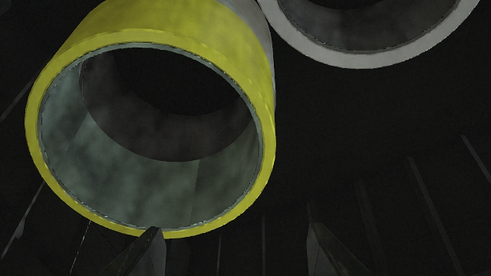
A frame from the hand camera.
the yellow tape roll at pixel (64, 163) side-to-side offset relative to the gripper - Left by 6.5 cm.
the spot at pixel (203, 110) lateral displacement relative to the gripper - Left by 1.9 cm.
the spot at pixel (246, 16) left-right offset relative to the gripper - Right by 0.5 cm.
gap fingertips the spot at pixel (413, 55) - 11.8 cm.
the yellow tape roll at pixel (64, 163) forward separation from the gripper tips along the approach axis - 4.9 cm.
